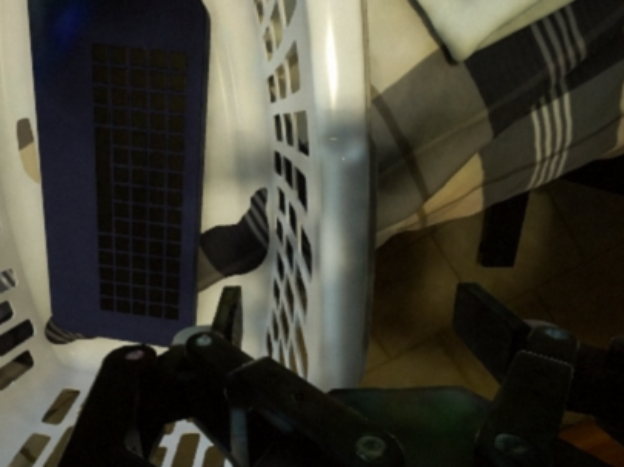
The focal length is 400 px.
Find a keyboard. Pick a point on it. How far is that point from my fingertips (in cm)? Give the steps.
Where the fingertips would meet: pixel (345, 292), depth ≈ 17.3 cm
Keyboard: pixel (126, 88), depth ≈ 38.5 cm
Forward = object depth - fingertip depth = 38.5 - 17.3 = 21.2 cm
Right of the fingertips ≈ -17.2 cm
Down from the fingertips ≈ -16.8 cm
Straight-line distance = √(forward² + right² + down²) = √(21.2² + (-17.2)² + (-16.8)²) = 32.1 cm
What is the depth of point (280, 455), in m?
0.08
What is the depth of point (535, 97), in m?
0.37
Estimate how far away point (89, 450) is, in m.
0.08
